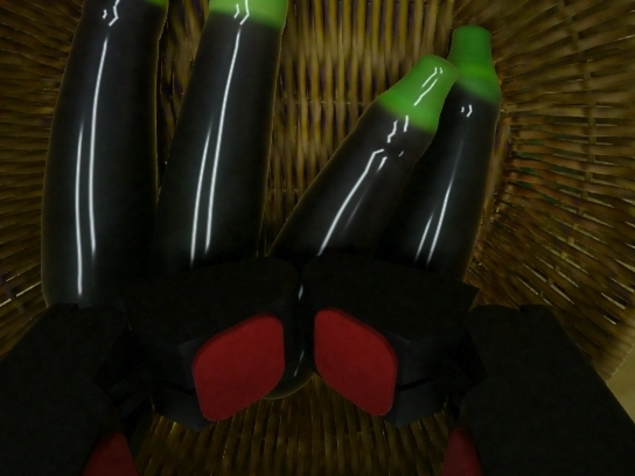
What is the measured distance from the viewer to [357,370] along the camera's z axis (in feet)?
0.425

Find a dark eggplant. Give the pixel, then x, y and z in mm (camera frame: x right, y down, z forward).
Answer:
(211, 123), at (-38, -41, 142)

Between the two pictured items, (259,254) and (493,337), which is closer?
(493,337)

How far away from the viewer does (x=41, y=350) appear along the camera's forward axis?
4.25 inches

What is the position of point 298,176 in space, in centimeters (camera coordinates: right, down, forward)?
(-0.9, -2.9, 18.9)

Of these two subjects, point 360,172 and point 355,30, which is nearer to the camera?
point 360,172

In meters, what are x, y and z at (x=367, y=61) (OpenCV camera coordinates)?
(0.021, -0.076, 0.171)

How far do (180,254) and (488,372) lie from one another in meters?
0.109

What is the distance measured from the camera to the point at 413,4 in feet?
0.541

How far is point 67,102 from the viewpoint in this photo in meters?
0.140

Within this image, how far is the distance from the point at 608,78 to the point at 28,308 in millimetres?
234

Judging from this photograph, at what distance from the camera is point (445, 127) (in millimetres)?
155

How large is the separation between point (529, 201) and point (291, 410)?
0.149 m

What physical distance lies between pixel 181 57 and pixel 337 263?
110 mm

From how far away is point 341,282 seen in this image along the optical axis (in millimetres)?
135

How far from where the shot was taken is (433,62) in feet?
0.424

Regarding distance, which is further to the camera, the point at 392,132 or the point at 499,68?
the point at 499,68

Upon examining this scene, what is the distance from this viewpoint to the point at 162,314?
0.122 meters
